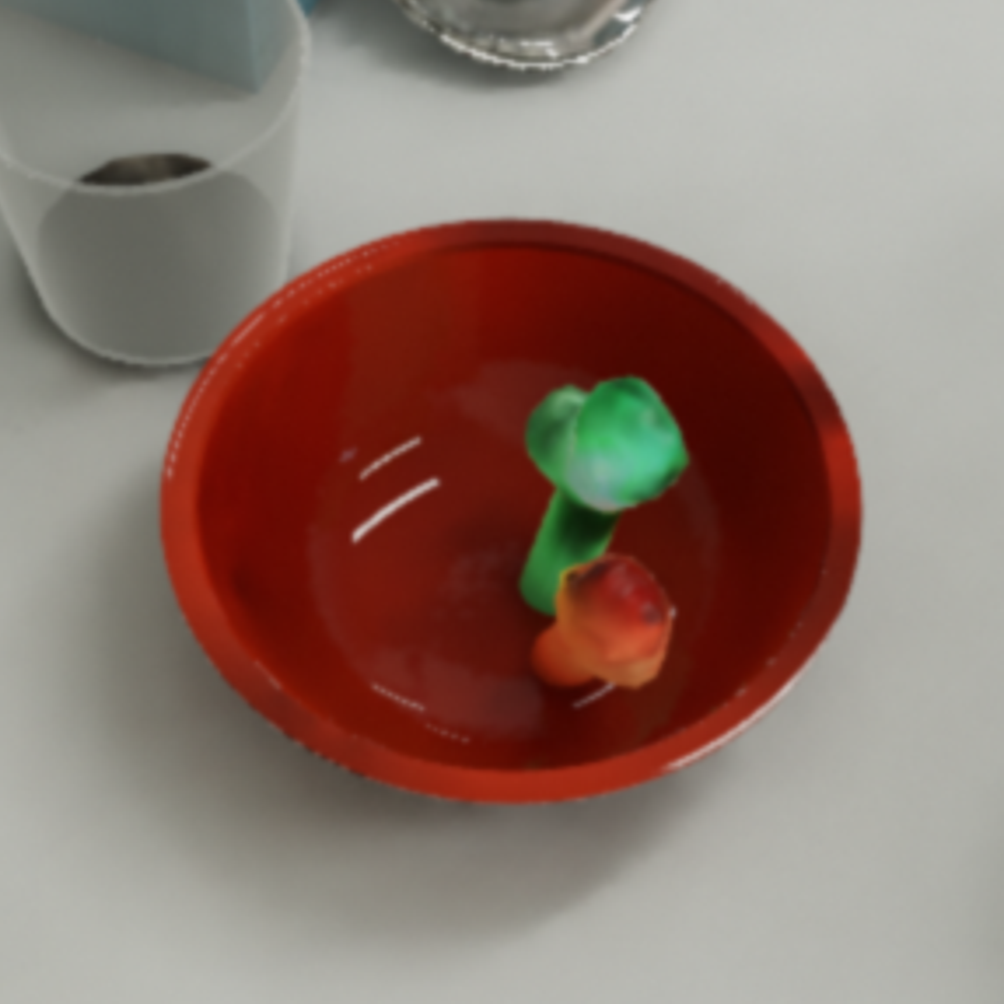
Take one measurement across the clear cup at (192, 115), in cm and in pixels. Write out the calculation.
Physical span ≈ 8.4 cm
Endpoints: (0, 205), (311, 60)
Span in pixels = sqrt((311 - 0)^2 + (205 - 60)^2) = 343 px
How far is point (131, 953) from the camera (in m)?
0.648
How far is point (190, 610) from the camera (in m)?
0.631
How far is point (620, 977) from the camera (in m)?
0.654
